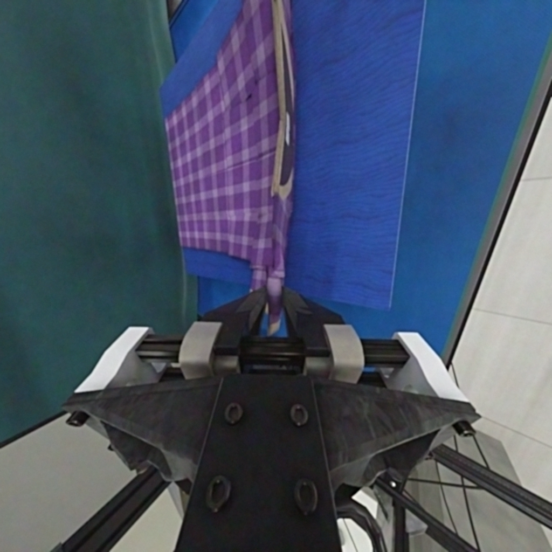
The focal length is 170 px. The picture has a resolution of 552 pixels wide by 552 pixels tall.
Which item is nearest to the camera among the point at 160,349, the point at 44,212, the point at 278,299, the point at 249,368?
the point at 160,349

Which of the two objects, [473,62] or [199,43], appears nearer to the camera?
[473,62]

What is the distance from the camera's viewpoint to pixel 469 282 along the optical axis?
21.3 centimetres

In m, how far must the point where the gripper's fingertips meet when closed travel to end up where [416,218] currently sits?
0.23

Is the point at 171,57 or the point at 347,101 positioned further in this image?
the point at 171,57

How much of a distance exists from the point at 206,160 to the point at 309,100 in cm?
21.5

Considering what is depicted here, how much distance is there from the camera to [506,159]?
0.18 meters

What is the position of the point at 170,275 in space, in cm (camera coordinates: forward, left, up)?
(59.1, 37.7, 0.3)

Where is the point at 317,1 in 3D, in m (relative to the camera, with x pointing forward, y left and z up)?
(0.175, -0.043, 0.289)

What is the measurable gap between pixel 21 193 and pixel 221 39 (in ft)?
1.61

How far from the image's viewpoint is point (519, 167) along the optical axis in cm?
17.6

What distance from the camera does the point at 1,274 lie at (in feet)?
1.12

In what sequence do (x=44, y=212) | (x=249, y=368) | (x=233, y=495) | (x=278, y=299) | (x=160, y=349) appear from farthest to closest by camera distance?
(x=44, y=212) → (x=278, y=299) → (x=249, y=368) → (x=160, y=349) → (x=233, y=495)

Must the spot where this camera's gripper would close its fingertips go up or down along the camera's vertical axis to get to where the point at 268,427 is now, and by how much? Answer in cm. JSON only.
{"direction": "down", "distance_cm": 2.5}

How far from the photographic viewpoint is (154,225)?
0.53 m

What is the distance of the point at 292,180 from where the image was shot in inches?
8.46

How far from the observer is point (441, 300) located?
23.2cm

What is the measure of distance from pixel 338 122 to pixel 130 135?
0.58 metres

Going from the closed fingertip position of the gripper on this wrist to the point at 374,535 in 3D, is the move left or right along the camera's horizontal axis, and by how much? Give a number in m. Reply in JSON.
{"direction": "right", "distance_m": 0.030}

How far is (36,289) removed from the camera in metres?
0.38

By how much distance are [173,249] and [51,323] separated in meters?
0.33

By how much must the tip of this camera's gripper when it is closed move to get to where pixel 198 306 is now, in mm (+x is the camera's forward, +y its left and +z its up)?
(487, 304, -108)

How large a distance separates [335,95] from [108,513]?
0.56 metres

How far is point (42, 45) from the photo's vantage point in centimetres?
33.1

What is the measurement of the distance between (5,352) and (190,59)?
0.71 meters

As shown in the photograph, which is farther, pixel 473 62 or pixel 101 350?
pixel 101 350

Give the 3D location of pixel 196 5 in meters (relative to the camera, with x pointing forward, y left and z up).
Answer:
(0.378, 0.181, 0.617)
